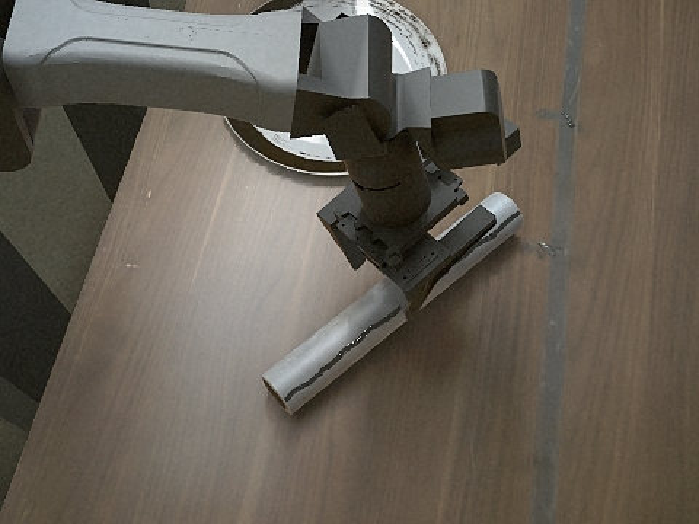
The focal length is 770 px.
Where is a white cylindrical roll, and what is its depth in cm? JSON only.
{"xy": [366, 334], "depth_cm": 72.3}
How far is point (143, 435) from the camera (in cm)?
73.1
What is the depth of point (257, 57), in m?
0.48
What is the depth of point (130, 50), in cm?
47.6
